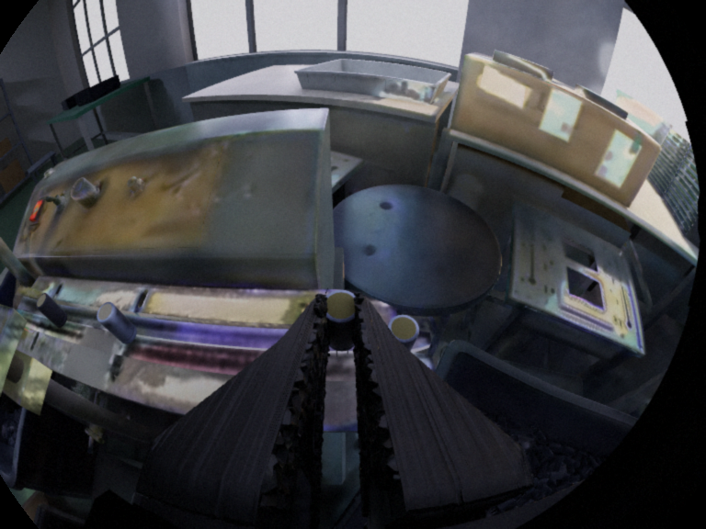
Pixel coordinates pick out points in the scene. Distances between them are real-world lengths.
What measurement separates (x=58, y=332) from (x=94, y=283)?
1.92 inches

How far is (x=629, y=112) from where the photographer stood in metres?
0.502

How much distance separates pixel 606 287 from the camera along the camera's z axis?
0.431m

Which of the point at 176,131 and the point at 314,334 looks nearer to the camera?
the point at 314,334

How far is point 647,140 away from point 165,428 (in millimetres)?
909

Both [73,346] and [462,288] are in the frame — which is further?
[462,288]

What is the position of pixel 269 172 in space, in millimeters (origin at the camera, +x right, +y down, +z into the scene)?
(-51, -57, 163)

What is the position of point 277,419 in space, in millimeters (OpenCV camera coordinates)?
(-12, 24, 38)

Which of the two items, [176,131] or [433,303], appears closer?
[176,131]

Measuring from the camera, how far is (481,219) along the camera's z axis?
54.3 centimetres

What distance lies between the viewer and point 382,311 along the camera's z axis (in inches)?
5.53

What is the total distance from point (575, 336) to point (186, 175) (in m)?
0.600

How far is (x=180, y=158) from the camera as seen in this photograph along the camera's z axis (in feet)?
0.551

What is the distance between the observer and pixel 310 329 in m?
0.071

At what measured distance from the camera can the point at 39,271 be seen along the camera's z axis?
157mm

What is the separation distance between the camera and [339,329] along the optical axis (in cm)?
9.3

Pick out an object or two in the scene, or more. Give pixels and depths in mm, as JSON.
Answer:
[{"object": "rectangular stool", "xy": [529, 262], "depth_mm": 474}, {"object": "brown carton", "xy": [623, 149], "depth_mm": 372}]

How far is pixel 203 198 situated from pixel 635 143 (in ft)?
2.473
